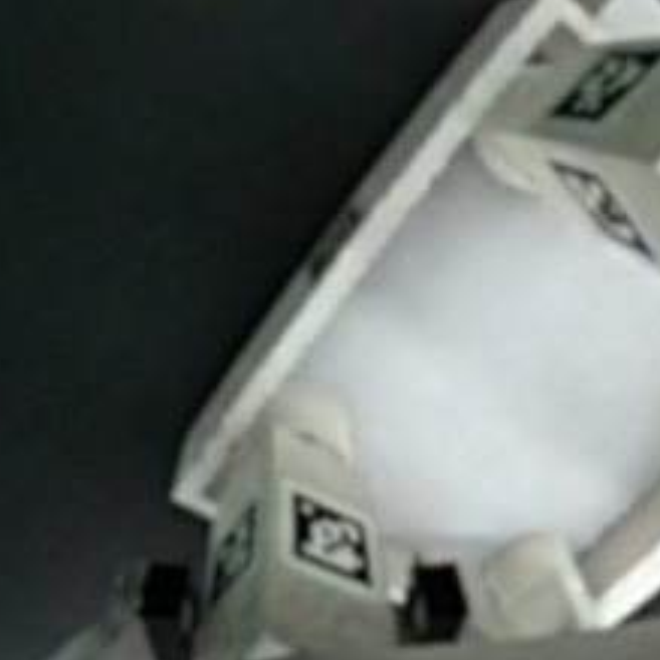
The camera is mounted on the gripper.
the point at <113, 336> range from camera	160 mm
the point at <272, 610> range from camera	82 mm
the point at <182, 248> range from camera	151 mm
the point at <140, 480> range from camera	181 mm
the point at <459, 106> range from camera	111 mm
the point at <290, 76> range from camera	135 mm
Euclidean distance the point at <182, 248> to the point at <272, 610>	103 mm
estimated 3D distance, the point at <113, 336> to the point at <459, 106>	116 mm
